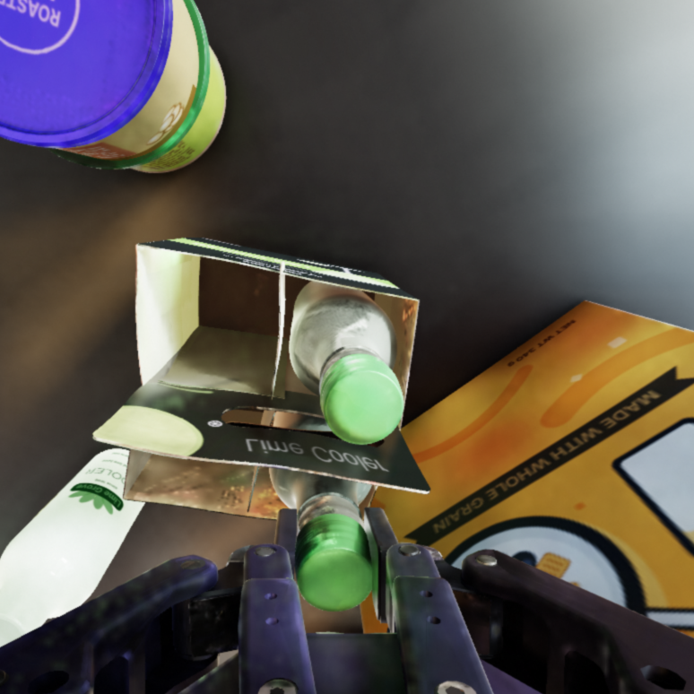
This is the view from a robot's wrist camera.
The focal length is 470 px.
[request] I'm wondering how far the spot at column 39, row 277 is from the spot at column 476, row 265. [m] Just the number.
[reply] 0.274
[request] What's the camera depth reading for the spot at column 344, row 599? [m] Just the number.
[reply] 0.144
[request] Is the spot at column 377, row 568 or the spot at column 476, row 265 the nearer one?
[reply] spot at column 377, row 568
[request] How much distance separates the camera from the spot at column 464, row 111? [m] Just the number.
[reply] 0.282
[request] What's the camera's distance to the spot at column 481, row 360? [m] Just the number.
[reply] 0.319
[request] Estimate the camera's range to the spot at column 39, row 277. [m] Just the number.
[reply] 0.284
[request] Estimate depth: the spot at column 478, row 277. [m] Just the number.
[reply] 0.306
